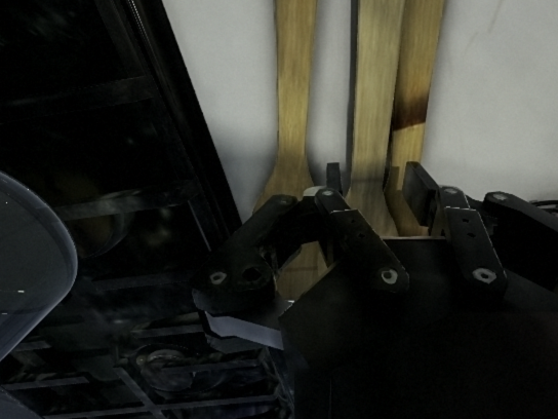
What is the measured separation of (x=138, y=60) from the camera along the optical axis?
15.2 cm

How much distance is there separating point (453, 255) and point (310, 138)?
12.3 cm

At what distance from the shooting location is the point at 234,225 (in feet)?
0.724

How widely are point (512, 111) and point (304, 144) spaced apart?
132mm

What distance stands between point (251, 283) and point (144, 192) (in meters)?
0.129

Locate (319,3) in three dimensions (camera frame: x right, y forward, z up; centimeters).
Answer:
(2.2, 14.3, 10.7)

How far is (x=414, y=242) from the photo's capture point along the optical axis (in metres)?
0.093

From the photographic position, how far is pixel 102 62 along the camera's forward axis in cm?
19.7

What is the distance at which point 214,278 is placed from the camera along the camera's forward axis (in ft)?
0.276

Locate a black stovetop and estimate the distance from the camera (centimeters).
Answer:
(157,111), 16.5 centimeters

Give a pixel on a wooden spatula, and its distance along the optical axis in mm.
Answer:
[379, 83], 146 mm

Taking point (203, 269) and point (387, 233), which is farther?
point (387, 233)

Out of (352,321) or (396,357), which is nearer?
(396,357)

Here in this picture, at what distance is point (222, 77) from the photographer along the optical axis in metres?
0.169

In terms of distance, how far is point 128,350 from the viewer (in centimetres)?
34.3

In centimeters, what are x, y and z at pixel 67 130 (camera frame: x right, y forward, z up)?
(-14.3, 21.7, 5.4)

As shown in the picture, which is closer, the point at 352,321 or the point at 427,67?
the point at 352,321

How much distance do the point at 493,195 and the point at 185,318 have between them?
0.239 metres

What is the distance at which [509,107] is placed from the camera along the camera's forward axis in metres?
0.153
